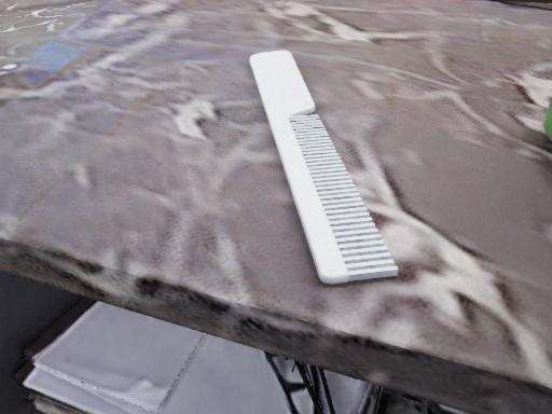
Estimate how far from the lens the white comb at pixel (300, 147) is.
17.1 cm.

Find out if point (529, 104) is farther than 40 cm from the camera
No.

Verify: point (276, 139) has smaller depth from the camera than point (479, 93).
Yes.

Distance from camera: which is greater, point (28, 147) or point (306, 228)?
Point (28, 147).

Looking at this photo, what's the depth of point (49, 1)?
42.2 cm.

